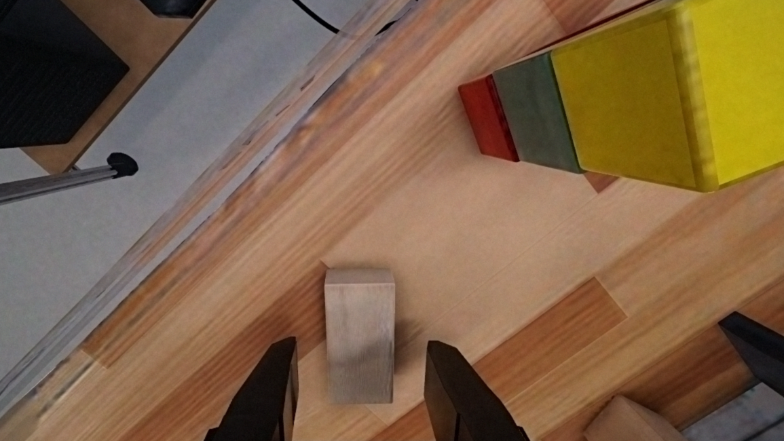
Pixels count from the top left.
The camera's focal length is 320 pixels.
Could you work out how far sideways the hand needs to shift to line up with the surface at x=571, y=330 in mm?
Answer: 101 millimetres to the right.
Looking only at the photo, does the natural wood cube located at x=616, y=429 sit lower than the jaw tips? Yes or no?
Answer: Yes.
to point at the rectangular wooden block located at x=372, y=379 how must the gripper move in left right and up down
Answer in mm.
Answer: 5 millimetres to the right, 15 millimetres down.
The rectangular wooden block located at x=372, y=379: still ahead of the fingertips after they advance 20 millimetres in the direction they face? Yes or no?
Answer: No.
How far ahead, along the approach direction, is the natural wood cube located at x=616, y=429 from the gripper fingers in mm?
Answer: 11 millimetres.
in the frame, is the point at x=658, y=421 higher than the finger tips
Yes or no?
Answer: No.
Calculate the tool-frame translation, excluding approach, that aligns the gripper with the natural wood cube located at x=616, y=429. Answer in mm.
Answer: 123 millimetres to the right, 48 millimetres down.
